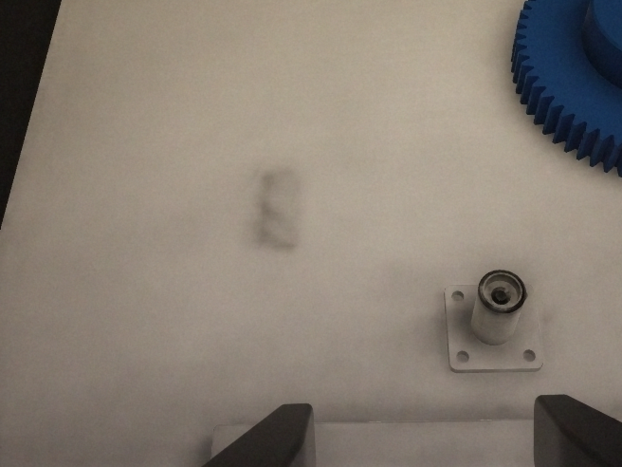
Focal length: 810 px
How far should I advance the hand so its fingertips are level with the large blue gear seen at (597, 86)? Give it in inches. Round it. Don't use digits.
three inches

How far off is point (335, 270) from the fingertips in each gripper direction? Give it in inches. Round it. Don't use digits.
left: one inch, then up: zero inches, then forward: two inches

Is the gripper to the left of the large blue gear seen at (597, 86) in the image?
yes

